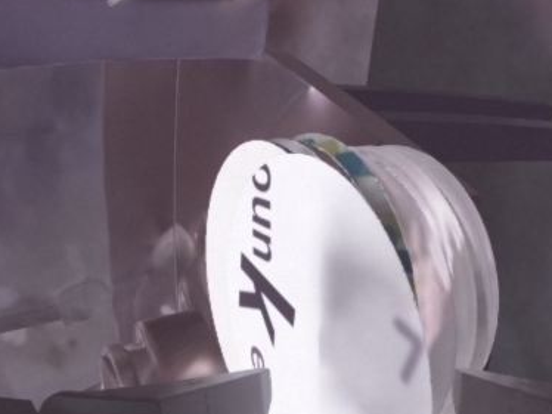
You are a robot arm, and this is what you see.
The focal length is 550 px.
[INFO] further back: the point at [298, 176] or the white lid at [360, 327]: The point at [298, 176].
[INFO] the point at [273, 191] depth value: 199 mm.
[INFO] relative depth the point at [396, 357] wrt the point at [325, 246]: -28 mm.
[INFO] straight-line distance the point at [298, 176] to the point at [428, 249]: 53 mm.
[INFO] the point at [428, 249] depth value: 188 mm.
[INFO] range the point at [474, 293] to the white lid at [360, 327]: 66 mm.
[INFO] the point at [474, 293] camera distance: 198 mm.
